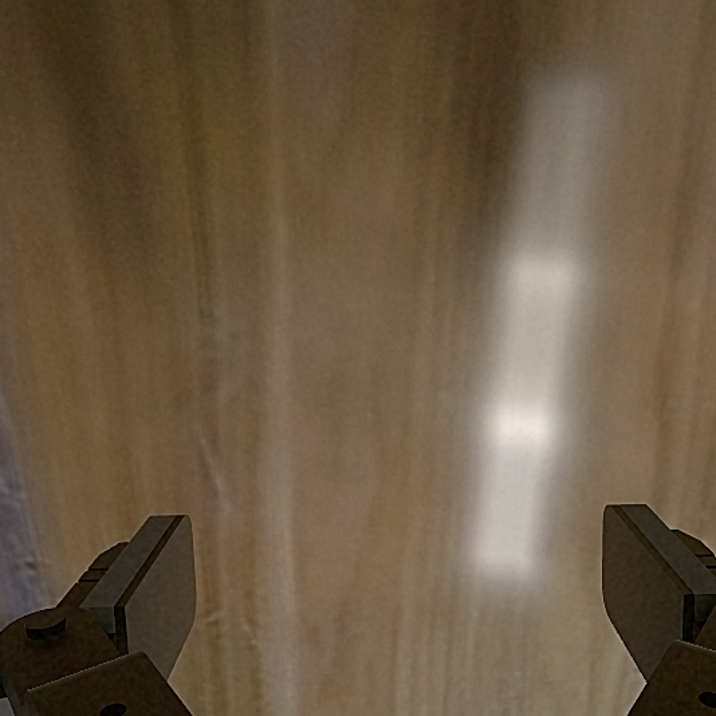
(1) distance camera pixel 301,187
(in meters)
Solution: ~0.191 meters
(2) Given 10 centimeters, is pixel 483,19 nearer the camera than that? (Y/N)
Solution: N
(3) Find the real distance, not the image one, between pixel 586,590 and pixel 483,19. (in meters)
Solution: ~0.176 meters
